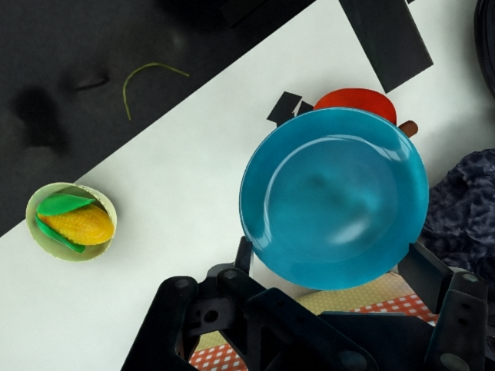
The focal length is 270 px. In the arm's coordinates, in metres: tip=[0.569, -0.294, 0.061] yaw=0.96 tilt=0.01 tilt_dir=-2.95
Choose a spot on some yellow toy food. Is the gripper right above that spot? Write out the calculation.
Yellow toy food: pixel (93, 224)
Going straight down, the gripper lands at: (300, 190)
Gap right in the image ≈ -0.190 m
Gap up in the image ≈ -0.021 m
Image right, in the arm's axes = (cos(yaw), sin(yaw)) = (cos(0.96), sin(0.96)) = (0.574, 0.819)
Image up, in the arm's axes = (-sin(yaw), cos(yaw)) = (-0.819, 0.574)
Move = gap right · image right + gap up · image up = -0.190 · (0.574, 0.819) + (-0.021) · (-0.819, 0.574) = (-0.092, -0.168) m
Goal = tip + move = (0.569, -0.294) + (-0.092, -0.168) = (0.477, -0.462) m
Distance to move = √((-0.092)² + (-0.168)²) = 0.192 m
Lined up (within 0.02 m)? 0.192 ≥ 0.02, so no
